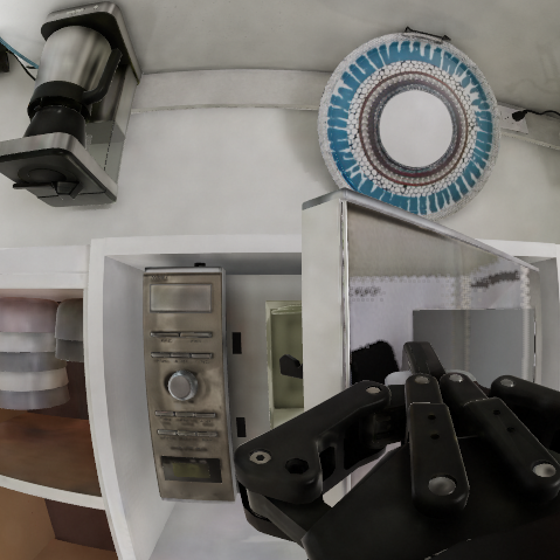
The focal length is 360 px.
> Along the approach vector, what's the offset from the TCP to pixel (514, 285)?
16.3 centimetres
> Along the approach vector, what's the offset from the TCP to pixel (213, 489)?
11.2 centimetres
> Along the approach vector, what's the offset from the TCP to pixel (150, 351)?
14.8 centimetres
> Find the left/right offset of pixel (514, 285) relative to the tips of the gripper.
13.6 centimetres to the right
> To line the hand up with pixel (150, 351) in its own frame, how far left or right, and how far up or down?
23.0 centimetres to the left / 7.0 centimetres down
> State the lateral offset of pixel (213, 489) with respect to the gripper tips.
17.0 centimetres to the left
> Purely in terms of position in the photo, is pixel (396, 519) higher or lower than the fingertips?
Lower
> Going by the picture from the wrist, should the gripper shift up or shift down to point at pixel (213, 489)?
Down
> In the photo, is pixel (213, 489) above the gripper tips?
No
